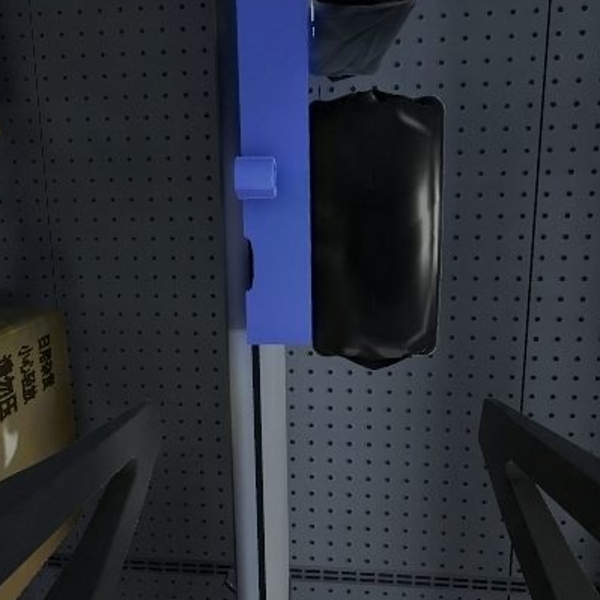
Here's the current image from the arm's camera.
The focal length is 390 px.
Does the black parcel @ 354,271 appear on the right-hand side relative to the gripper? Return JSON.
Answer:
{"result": true}
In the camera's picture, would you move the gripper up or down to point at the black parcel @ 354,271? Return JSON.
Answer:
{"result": "up"}
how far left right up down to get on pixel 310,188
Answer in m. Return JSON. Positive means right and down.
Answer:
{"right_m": -0.002, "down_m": -0.046}
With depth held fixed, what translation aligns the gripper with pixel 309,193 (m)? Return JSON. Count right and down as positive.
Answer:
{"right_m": -0.003, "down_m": -0.045}
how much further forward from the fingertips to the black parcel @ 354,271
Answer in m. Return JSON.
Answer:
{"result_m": 0.078}
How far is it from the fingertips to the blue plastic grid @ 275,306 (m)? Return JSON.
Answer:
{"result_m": 0.074}
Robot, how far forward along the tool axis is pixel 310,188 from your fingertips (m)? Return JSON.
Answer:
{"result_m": 0.088}
